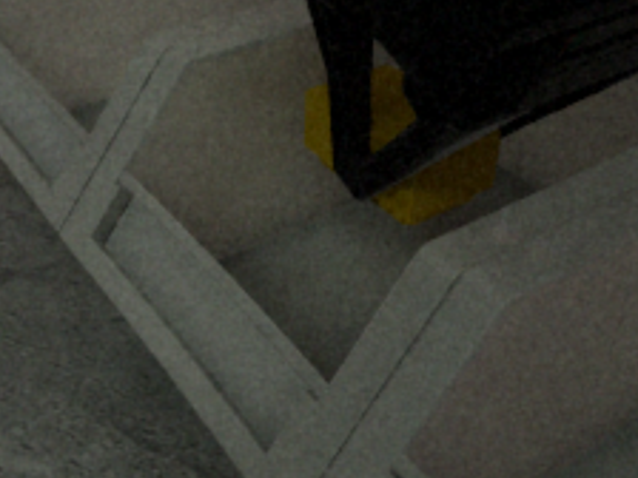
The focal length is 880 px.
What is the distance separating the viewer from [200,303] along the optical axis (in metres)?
0.224

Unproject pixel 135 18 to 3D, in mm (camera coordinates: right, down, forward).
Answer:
(-78, -94, 363)

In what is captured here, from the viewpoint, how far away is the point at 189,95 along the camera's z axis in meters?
0.249

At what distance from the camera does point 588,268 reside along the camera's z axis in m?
0.182

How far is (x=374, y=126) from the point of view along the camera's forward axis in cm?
24.3

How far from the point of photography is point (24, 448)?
0.236 m

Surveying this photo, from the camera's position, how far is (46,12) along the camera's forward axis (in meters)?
0.336

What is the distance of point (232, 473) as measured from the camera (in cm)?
23.4

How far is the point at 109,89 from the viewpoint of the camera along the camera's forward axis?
375mm

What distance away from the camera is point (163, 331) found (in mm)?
224
